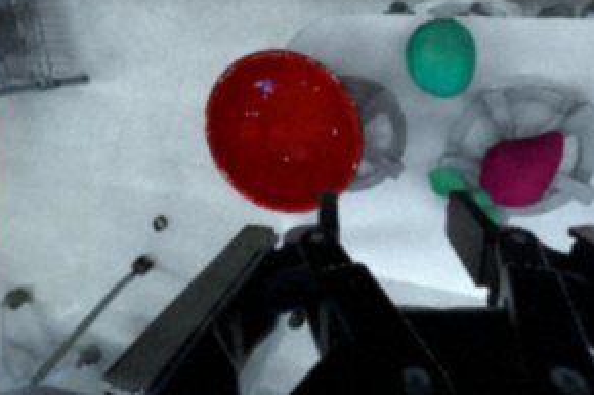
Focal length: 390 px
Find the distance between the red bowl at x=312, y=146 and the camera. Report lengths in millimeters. about 411 millimeters
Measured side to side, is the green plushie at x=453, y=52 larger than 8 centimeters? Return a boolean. false
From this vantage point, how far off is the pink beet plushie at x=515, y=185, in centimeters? about 32.2 centimeters
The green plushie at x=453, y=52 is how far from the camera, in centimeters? about 31.7 centimeters
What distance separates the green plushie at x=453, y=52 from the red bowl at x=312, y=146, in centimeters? about 16.7 centimeters
